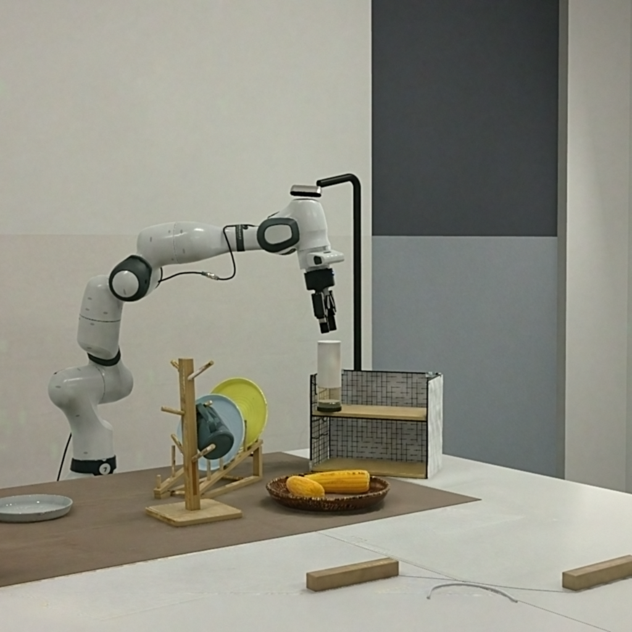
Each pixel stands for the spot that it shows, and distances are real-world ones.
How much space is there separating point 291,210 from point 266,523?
0.865 metres

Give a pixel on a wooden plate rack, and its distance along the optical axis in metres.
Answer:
(255,477), 2.865 metres

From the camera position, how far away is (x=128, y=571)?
6.805 feet

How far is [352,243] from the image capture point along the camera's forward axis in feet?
13.931

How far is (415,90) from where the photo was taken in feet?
14.668

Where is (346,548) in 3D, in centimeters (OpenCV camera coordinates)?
(5.9, 44.6, 223.0)

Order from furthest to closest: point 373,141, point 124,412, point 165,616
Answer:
1. point 373,141
2. point 124,412
3. point 165,616

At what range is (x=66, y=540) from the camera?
7.525 ft

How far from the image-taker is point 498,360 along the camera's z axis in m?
4.822

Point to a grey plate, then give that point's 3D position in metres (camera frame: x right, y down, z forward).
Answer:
(58,507), at (-0.570, 0.422, 2.568)

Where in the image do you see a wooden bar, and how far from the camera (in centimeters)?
(335, 579), 196.4 centimeters

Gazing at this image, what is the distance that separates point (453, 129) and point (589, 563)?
2.762 metres

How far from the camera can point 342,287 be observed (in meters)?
4.226

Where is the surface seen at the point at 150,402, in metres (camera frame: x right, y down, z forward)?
(-0.536, 0.280, 3.756)

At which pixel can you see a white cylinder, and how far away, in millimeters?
(331, 399), 2951 millimeters

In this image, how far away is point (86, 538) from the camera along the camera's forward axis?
230.8 cm

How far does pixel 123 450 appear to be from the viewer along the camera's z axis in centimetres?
370.3

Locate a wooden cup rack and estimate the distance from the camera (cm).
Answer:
[215, 510], 248.9 cm

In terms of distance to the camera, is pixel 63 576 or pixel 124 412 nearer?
pixel 63 576

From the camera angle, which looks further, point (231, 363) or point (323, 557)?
point (231, 363)

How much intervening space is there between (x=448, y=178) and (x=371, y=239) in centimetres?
50.9

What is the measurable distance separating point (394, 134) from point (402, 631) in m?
2.918

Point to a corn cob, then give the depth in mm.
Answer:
(358, 481), 2652 mm
